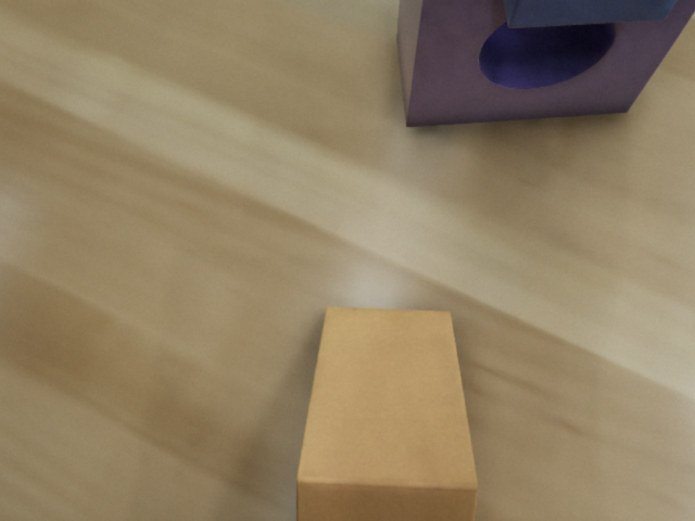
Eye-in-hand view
Tell me whether the surface at <675, 27> is closer to the camera than the surface at <236, 185>. Write 1 for yes and 0 for no.

1

Tell me whether the surface at <331, 109> is closer to the camera than the surface at <613, 402>. Write 1 for yes and 0 for no.

0

Give me the range from the camera to the surface at <665, 72>.

232 mm

Give the depth of the surface at <38, 320> relative to the camera.

206 mm

the camera and the surface at <345, 281> more than 500 mm apart? Write 1 for yes and 0 for no.

0

Please give distance of the surface at <345, 281> from the surface at <613, 402>.

85 mm

How far are the surface at <665, 72> and the surface at <675, 27> from each other?

49 mm

